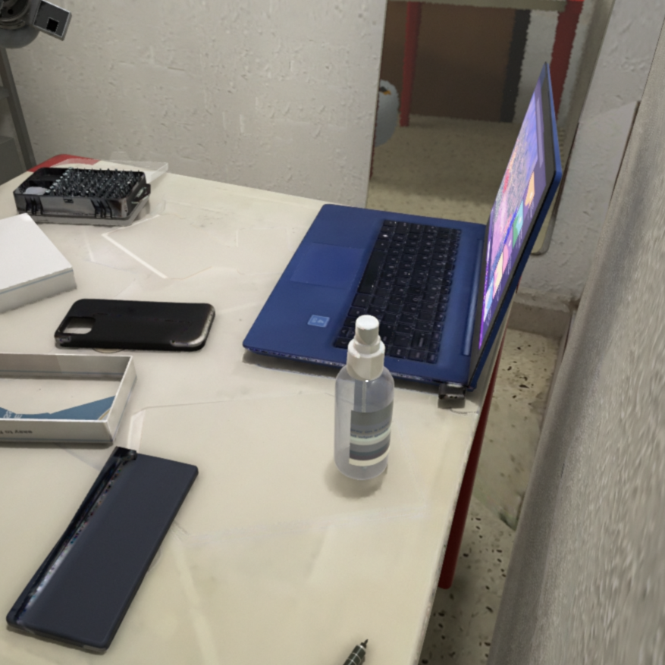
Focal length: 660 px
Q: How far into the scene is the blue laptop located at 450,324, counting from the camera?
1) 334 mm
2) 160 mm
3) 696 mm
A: 3)
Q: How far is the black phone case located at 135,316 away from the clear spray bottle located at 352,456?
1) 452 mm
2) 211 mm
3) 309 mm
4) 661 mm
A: 3)
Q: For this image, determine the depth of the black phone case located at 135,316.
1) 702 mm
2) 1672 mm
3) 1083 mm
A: 1)
